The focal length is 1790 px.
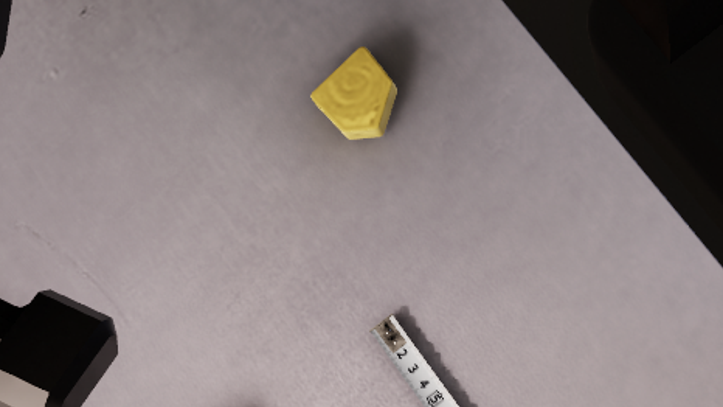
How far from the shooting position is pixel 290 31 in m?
1.016

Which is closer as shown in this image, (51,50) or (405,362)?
(405,362)

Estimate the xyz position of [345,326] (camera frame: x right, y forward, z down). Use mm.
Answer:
(-9, 972, 67)

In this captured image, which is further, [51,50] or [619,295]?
[51,50]

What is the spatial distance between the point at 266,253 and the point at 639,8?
0.572 meters

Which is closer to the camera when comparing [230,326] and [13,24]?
[230,326]

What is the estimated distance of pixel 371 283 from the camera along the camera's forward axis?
0.975 meters

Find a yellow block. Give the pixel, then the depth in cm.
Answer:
(360, 98), 98.0 cm

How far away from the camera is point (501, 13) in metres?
0.995

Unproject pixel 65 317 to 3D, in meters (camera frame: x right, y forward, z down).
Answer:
(-0.133, 0.805, 0.051)

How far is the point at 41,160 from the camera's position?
1.028 metres

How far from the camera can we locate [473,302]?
0.962 meters

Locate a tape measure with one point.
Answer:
[385,333]

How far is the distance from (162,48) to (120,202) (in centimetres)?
9.2

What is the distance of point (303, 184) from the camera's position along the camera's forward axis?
0.995 metres

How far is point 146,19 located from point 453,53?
0.596ft

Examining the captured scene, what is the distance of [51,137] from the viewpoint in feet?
3.380

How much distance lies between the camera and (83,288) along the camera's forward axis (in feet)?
3.301

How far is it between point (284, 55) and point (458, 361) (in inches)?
7.93
